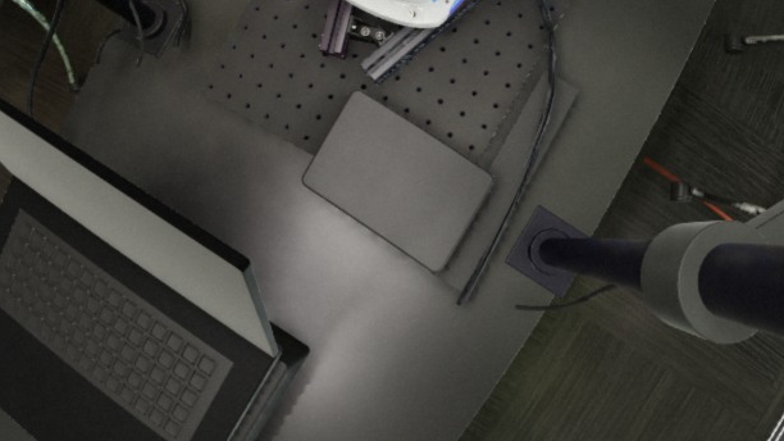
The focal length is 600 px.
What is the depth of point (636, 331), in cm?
121.6
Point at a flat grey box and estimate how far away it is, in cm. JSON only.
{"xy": [419, 177], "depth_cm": 55.1}
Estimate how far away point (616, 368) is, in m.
1.23
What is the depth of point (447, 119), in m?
0.57
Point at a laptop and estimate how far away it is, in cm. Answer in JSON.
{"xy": [122, 383], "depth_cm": 56.4}
